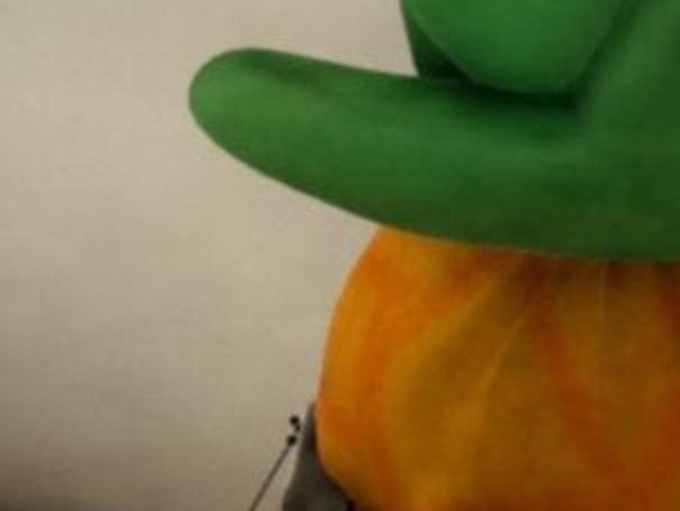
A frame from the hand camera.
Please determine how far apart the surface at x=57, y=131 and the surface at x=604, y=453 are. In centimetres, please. 11.4 centimetres.
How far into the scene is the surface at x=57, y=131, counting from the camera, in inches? 7.9 inches.
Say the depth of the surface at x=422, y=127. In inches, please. 4.3 inches.
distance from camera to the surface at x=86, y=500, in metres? 0.255 metres.
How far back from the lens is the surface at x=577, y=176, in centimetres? 10.9 centimetres.
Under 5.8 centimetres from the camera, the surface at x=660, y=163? No.
